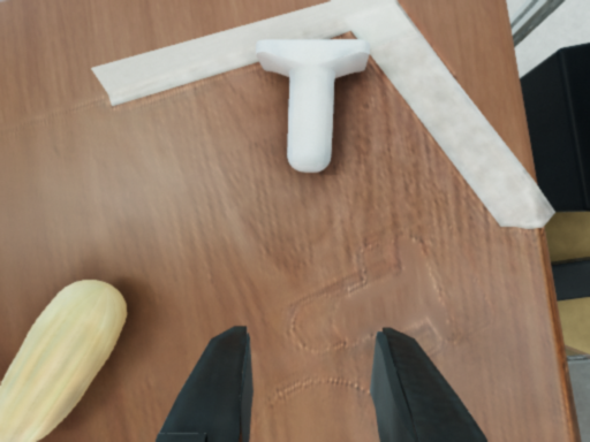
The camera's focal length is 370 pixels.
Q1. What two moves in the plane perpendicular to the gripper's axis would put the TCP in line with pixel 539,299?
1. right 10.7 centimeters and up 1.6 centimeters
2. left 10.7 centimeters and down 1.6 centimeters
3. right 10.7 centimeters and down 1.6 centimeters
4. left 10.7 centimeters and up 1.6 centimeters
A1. 3.

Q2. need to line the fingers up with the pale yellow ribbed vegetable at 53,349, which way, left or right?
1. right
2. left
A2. 2.

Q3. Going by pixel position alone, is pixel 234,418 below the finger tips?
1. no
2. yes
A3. 2.

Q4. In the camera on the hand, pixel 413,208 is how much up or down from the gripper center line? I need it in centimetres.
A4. up 2.0 centimeters

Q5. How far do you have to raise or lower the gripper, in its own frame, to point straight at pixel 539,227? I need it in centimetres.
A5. up 1.4 centimeters

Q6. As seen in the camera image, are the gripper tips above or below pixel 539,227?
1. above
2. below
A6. 2.

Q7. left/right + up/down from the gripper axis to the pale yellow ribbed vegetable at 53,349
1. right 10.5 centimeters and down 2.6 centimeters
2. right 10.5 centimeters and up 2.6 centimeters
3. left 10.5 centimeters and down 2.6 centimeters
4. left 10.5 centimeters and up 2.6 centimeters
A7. 3.

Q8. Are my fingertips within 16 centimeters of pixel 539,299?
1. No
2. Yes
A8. 2.

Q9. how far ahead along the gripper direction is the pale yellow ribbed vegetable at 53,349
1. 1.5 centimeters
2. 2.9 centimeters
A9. 2.

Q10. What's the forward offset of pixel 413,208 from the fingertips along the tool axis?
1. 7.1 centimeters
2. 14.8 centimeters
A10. 1.

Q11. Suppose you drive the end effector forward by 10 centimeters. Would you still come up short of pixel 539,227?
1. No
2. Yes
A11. 1.

